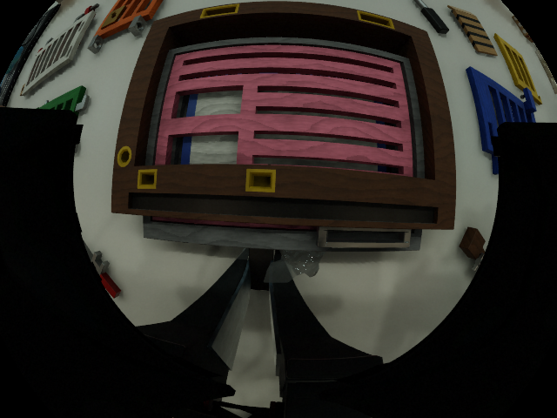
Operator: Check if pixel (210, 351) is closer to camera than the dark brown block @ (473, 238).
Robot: Yes
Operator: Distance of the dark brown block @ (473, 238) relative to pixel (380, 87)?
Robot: 124 mm
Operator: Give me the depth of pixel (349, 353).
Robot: 46 mm
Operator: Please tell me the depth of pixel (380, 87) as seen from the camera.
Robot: 98 mm
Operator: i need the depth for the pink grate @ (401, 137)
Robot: 99 mm
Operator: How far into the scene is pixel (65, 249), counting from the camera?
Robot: 10 mm
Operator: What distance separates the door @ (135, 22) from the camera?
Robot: 104 mm
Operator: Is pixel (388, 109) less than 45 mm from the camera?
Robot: No
